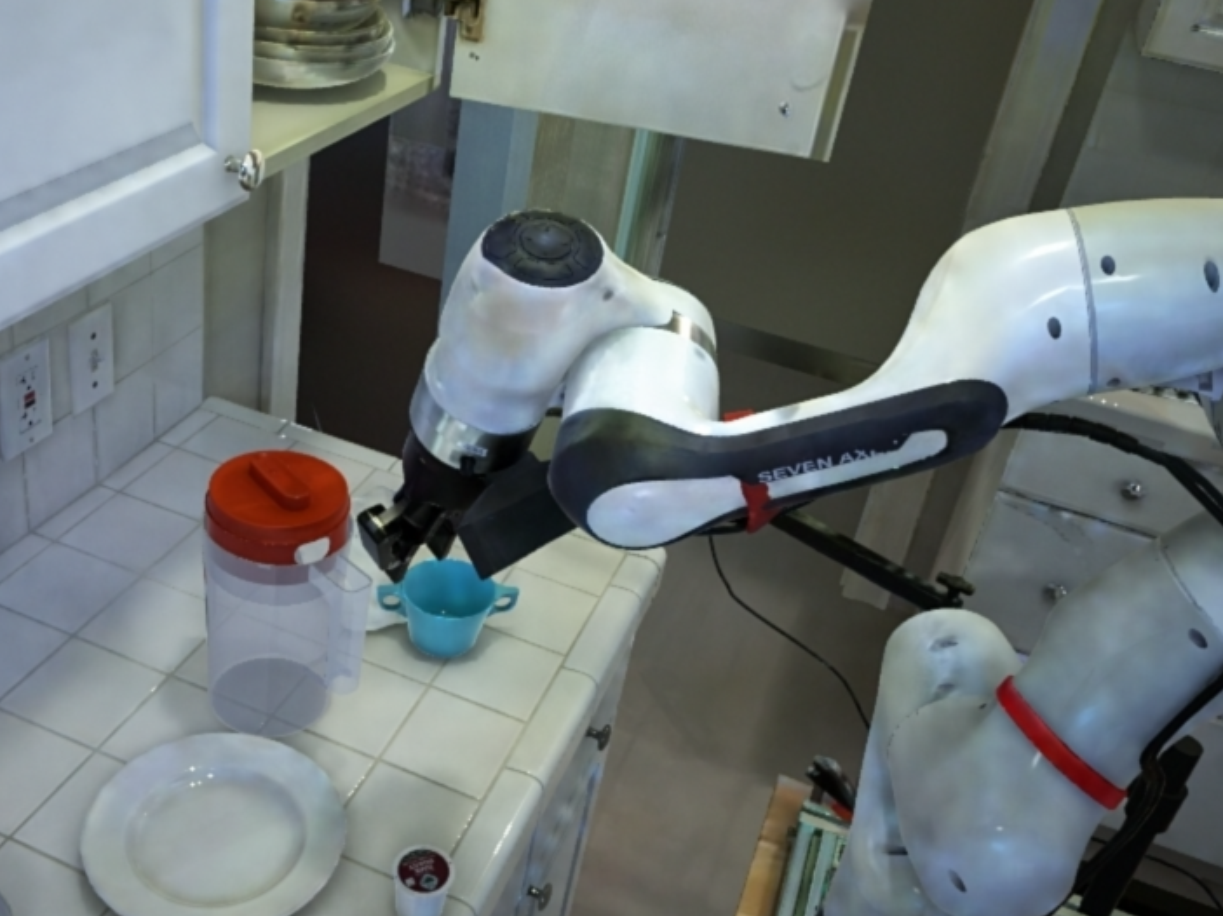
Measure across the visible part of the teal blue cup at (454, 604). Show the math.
Actual span ≈ 9.8 cm
Opposite edges: (416, 564), (479, 630)
Apparent span = √((479 − 416)² + (630 − 564)²) = 91 px
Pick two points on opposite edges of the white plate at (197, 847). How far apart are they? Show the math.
Actual span ≈ 21.0 cm
Opposite edges: (80, 836), (344, 836)
Apparent span = 344 − 80 = 264 px
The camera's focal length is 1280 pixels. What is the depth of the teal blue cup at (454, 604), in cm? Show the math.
Depth = focal length × actual span ÷ apparent span = 1280 × 9.8 ÷ 91 = 137.8 cm
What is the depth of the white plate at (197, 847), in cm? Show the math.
Depth = focal length × actual span ÷ apparent span = 1280 × 21.0 ÷ 264 = 101.8 cm
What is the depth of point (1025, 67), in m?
2.387
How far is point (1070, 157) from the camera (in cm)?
244.7
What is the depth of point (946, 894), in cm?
81.0
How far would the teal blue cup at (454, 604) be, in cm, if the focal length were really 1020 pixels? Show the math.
Depth = focal length × actual span ÷ apparent span = 1020 × 9.8 ÷ 91 = 109.8 cm
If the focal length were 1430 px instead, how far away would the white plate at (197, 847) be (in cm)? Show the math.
Depth = focal length × actual span ÷ apparent span = 1430 × 21.0 ÷ 264 = 113.8 cm
